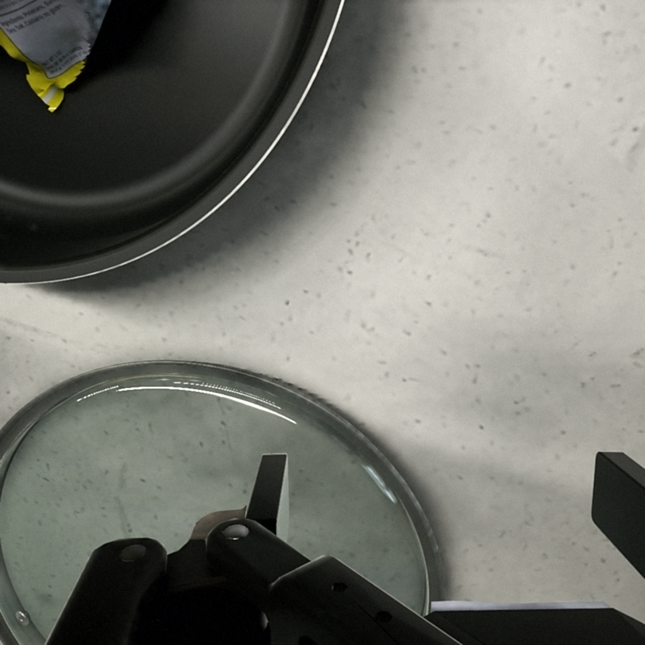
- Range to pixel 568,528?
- 11.2 inches
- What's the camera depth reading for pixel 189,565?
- 4.1 inches
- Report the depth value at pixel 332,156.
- 9.6 inches
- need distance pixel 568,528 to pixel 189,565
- 9.6 inches
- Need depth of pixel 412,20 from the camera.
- 8.8 inches
